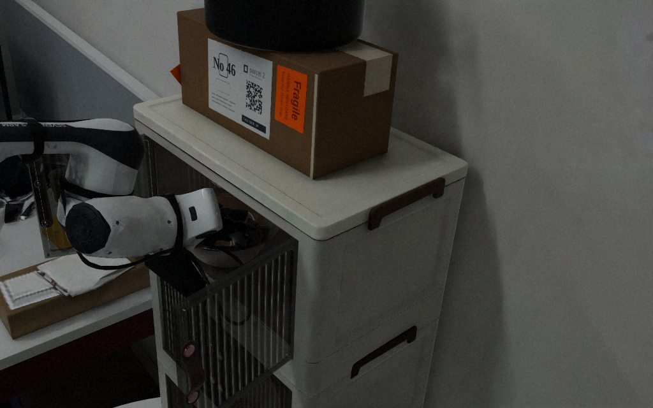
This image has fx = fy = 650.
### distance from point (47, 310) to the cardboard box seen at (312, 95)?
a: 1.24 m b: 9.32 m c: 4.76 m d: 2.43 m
a

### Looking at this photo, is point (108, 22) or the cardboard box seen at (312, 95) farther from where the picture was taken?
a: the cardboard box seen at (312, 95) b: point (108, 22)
b

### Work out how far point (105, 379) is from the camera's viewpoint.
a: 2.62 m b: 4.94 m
a

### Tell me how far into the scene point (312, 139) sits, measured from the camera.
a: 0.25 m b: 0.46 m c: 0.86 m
c

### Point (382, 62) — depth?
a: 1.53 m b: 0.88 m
b

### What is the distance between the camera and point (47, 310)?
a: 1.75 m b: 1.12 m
a

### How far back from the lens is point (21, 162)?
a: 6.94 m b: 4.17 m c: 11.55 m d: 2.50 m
d

